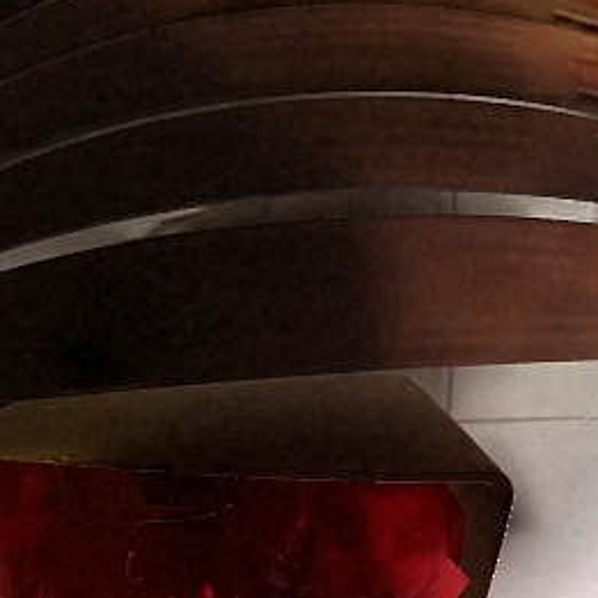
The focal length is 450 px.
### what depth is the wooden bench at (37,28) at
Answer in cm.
Close to 17.0 centimeters.

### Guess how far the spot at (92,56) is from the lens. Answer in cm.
Looks like 16.8 centimeters.

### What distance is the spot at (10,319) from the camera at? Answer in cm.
Depth: 17.1 centimeters.

